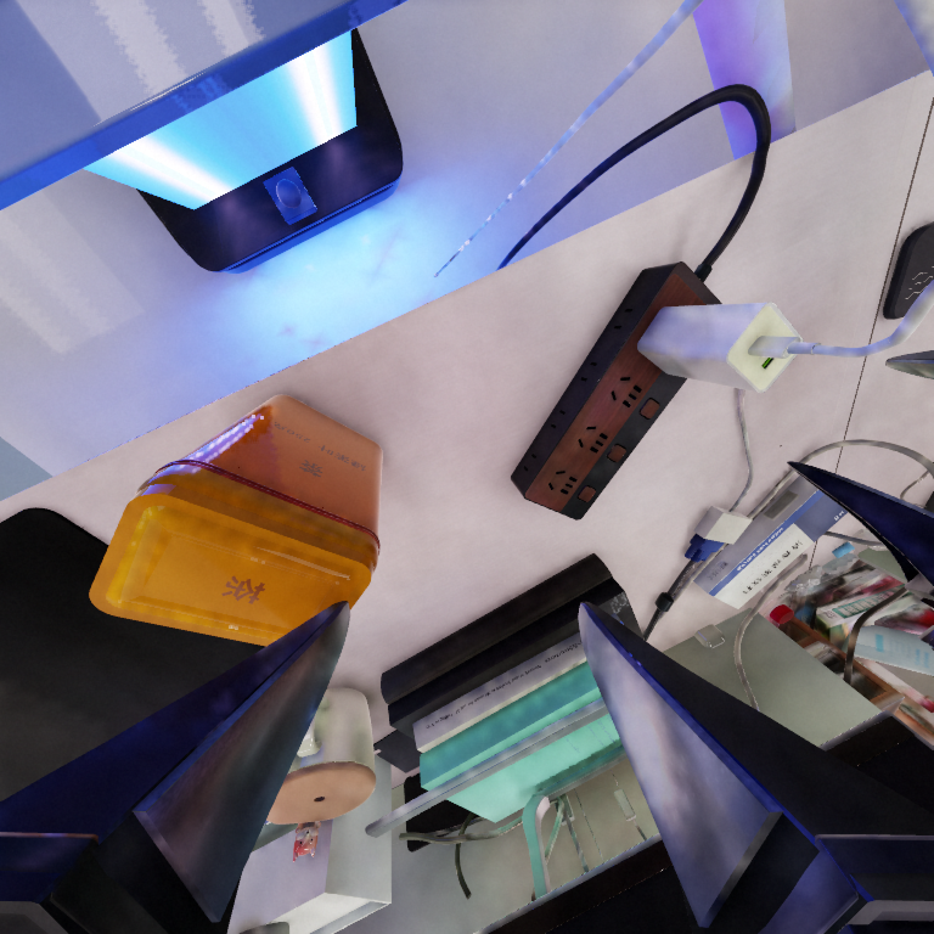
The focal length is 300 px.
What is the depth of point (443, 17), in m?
0.644
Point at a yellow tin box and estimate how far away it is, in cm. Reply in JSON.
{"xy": [300, 460], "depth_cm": 15.0}
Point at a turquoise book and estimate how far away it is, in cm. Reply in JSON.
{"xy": [556, 702], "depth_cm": 29.3}
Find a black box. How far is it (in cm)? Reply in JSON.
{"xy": [585, 569], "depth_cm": 33.1}
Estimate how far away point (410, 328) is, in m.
0.207
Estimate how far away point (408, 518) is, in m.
0.272
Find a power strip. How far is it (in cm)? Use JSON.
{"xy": [623, 401], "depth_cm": 24.0}
